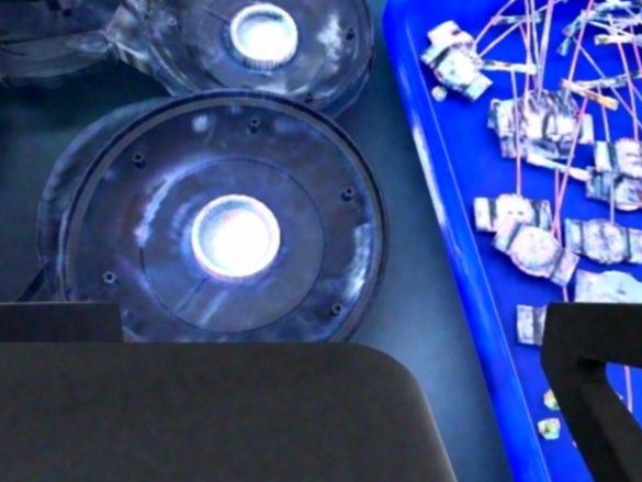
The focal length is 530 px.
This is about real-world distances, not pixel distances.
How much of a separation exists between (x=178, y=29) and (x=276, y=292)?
14.6 cm

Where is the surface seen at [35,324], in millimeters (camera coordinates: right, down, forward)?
(-43, 12, 79)

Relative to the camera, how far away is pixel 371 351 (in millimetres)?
32

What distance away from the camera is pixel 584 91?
0.289 meters

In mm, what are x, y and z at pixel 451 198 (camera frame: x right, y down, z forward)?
(60, -20, 247)

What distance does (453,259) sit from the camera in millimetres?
238

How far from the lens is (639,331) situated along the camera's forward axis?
81 mm

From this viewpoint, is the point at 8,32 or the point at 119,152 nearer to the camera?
the point at 119,152

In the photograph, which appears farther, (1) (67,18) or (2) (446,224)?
(1) (67,18)

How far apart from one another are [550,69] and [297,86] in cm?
16.0

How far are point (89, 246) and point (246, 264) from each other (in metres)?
0.057

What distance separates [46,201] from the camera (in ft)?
0.648

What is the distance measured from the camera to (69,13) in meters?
0.282

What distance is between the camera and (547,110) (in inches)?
11.24

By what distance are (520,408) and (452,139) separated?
14.9 cm

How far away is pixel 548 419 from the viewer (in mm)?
238

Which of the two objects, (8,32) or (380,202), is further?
(8,32)

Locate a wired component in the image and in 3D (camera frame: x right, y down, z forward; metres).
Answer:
[530,113], at (0.112, -0.068, 0.284)
